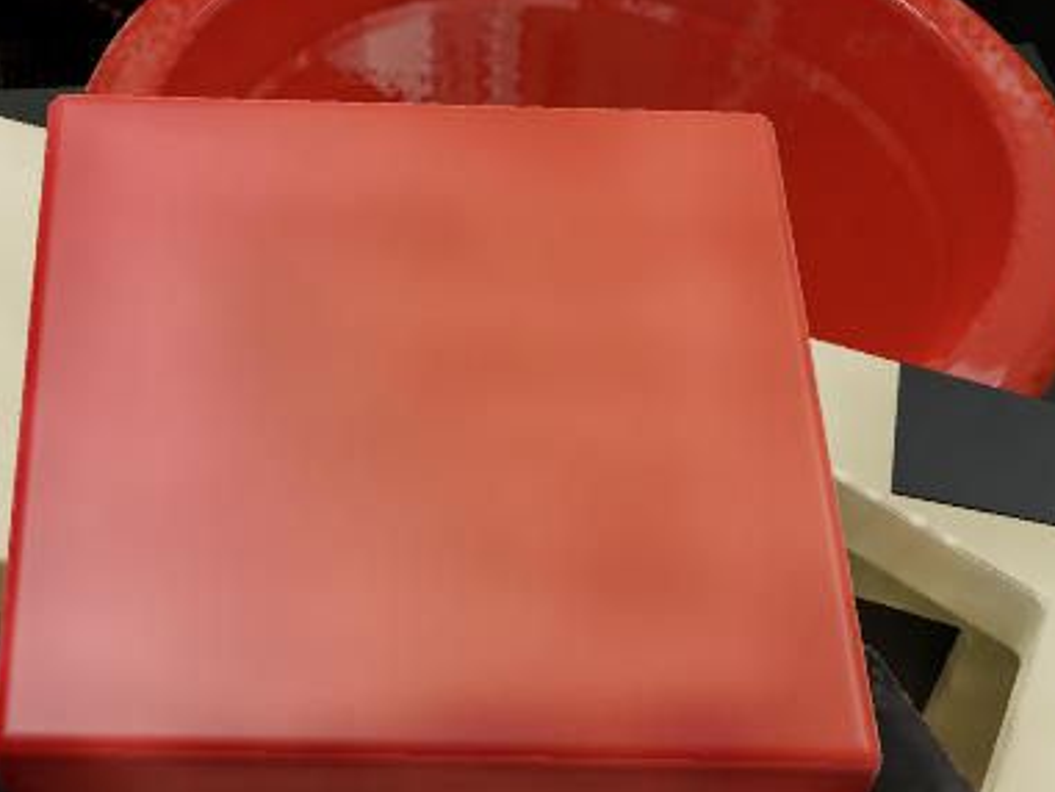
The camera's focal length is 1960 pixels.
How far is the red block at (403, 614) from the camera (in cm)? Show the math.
Real size ≈ 4.5 cm
Opposite edges: (3, 614), (857, 614)
Size in the image = 857 − 3 = 854 px
Depth = focal length × real size / size in the image = 1960 × 4.5 / 854 = 10.3 cm
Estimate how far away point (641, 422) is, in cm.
11.0
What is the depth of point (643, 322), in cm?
11.3
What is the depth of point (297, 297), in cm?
11.4
